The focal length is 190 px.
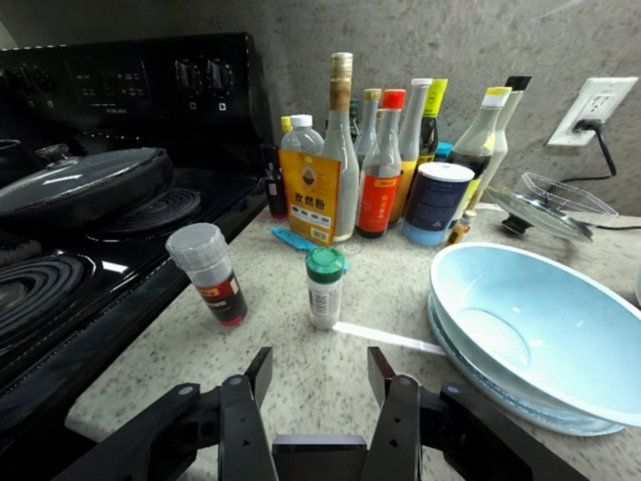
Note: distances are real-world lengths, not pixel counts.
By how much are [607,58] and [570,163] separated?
186 millimetres

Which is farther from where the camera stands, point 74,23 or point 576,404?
point 74,23

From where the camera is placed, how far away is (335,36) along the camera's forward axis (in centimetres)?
39.8

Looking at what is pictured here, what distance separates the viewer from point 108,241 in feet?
1.045

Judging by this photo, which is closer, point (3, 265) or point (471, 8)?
point (3, 265)

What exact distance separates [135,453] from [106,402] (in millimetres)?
237

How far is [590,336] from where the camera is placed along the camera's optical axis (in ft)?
0.660

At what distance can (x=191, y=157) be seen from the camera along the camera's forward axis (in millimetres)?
529

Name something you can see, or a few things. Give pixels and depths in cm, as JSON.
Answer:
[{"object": "frying pan", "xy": [64, 217], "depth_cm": 27.1}, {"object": "spice jar", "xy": [330, 308], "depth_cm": 22.0}, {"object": "light blue bowl", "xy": [543, 337], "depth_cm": 22.6}, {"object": "bottle", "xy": [375, 163], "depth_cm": 31.3}]

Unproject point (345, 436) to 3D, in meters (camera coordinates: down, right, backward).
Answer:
(0.066, 0.009, -0.065)

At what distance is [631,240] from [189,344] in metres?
0.832

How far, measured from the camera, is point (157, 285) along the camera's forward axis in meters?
0.265

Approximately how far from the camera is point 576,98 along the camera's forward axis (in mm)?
371

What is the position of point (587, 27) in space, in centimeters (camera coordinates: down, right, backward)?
(-35.9, 45.0, -32.3)

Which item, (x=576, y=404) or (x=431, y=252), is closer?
(x=576, y=404)

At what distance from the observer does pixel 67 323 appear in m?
0.200

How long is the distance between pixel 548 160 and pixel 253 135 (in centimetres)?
68.8

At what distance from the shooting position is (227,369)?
0.219m
